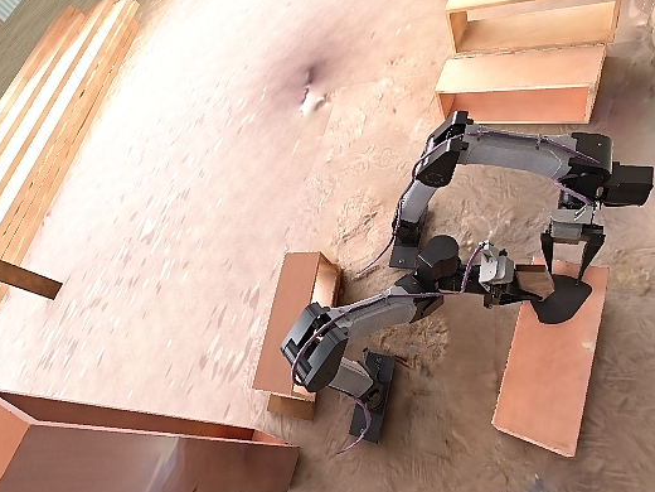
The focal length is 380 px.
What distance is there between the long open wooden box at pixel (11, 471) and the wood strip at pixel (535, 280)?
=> 77.6 cm
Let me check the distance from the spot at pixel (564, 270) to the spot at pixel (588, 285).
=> 4.9 cm
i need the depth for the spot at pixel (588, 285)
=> 73.6 cm
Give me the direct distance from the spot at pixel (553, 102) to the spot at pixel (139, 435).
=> 128.1 cm
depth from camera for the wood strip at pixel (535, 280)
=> 67.4 cm
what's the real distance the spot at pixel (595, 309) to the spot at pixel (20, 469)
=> 89.5 cm
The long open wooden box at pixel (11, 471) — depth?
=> 37.2 cm
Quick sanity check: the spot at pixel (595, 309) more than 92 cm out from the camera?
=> no
